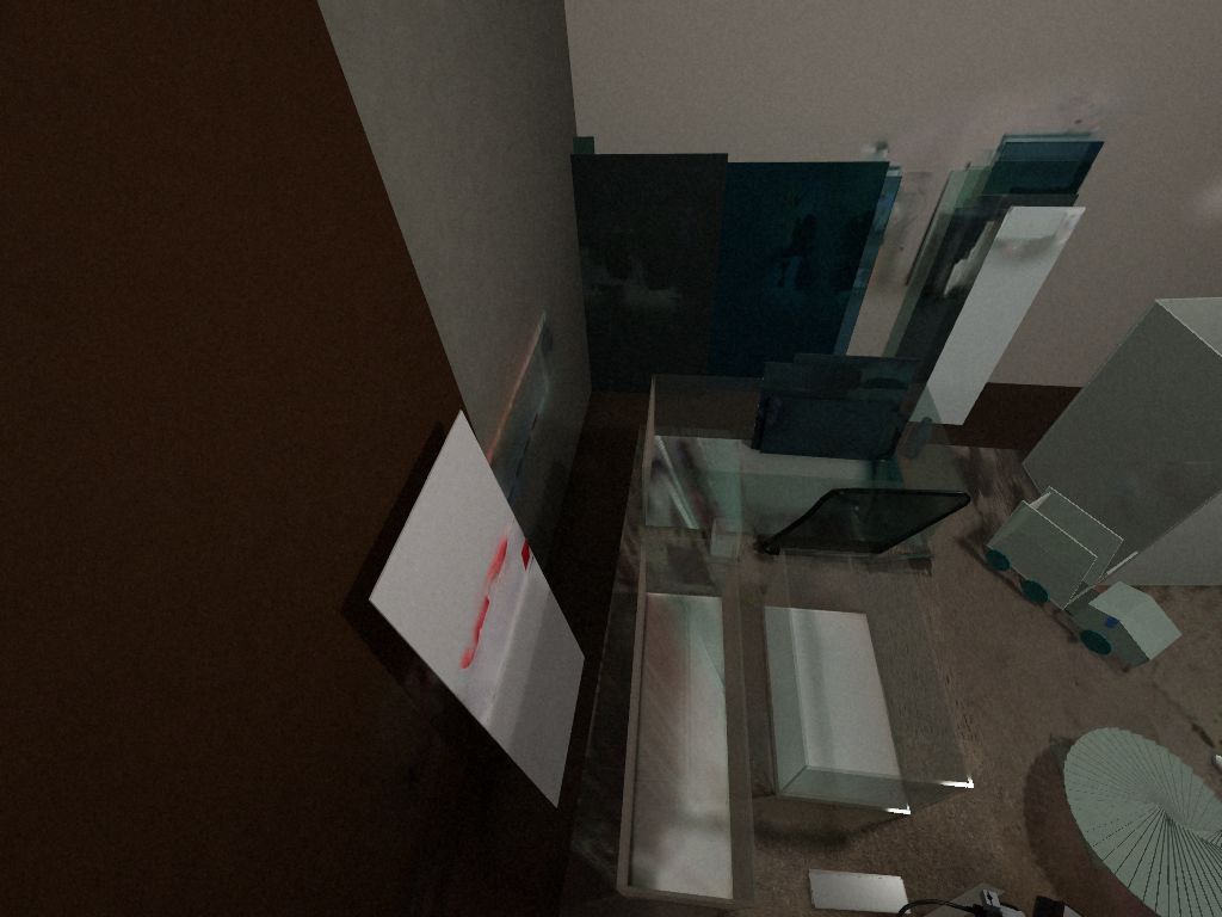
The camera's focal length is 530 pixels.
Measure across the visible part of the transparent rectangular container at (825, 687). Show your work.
True span ≈ 30.2 cm
Edge pixels: (768, 687), (941, 673)
Apparent span = √((941 − 768)² + (687 − 673)²) = 174 px
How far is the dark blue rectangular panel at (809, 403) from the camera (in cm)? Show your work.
True span ≈ 35.3 cm
Edge pixels: (759, 400), (899, 410)
Apparent span = √((899 − 759)² + (410 − 400)²) = 140 px
Depth = focal length × true span ÷ apparent span = 530 × 35.3 ÷ 140 = 133.6 cm
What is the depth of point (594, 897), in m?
0.879
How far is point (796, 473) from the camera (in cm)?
143.6
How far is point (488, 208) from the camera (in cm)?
134.3
